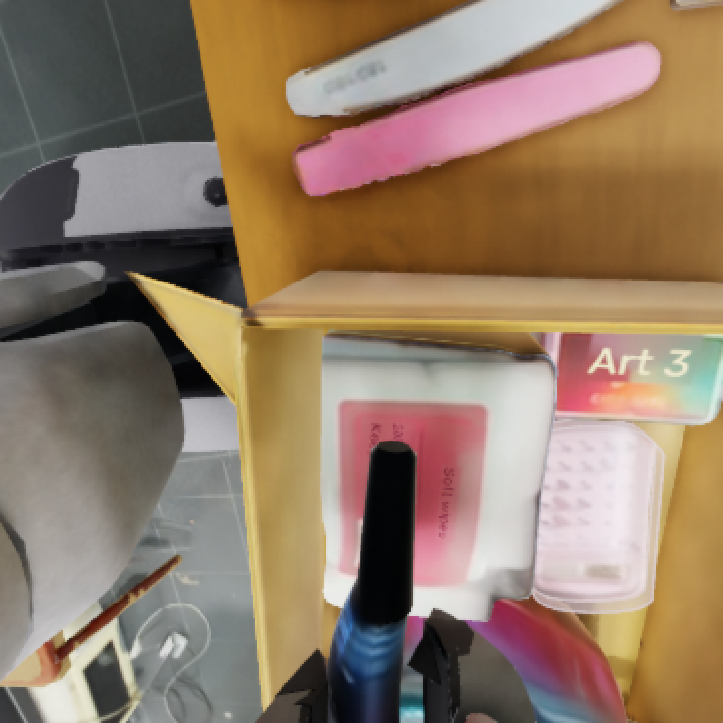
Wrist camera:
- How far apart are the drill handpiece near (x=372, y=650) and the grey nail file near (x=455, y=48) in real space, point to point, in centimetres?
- 24.3 centimetres
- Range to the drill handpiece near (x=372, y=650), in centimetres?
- 12.3 centimetres
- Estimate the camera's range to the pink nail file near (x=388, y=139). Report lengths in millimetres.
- 204 millimetres
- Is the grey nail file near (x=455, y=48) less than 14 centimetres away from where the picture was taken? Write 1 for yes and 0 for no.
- 0
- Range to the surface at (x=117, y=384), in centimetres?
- 29.4 centimetres
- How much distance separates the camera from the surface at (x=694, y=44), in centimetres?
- 17.5 centimetres
